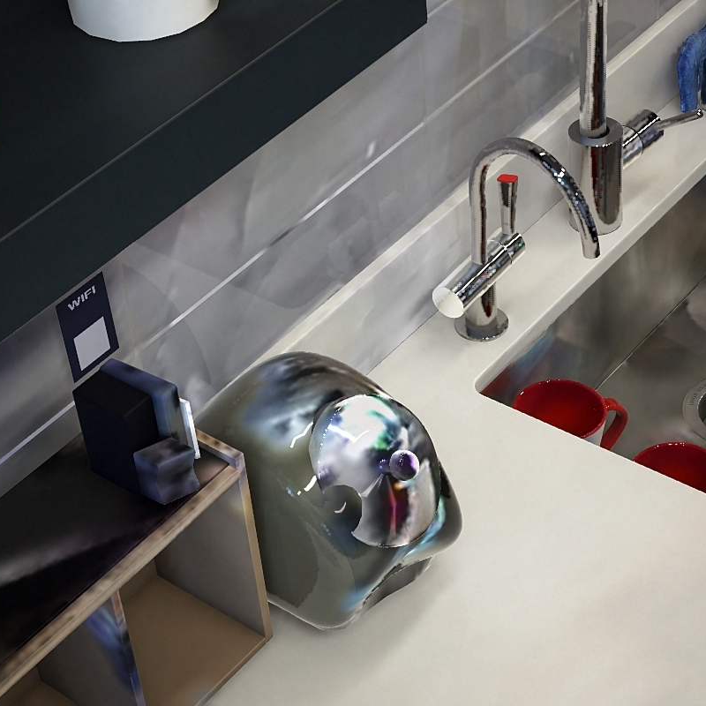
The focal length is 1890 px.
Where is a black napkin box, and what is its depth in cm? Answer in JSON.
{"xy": [123, 450], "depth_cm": 136.0}
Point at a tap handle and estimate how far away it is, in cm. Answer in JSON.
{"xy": [647, 133], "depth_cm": 191.5}
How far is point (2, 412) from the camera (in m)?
1.400
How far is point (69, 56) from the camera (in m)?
0.980
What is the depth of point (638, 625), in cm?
151.9
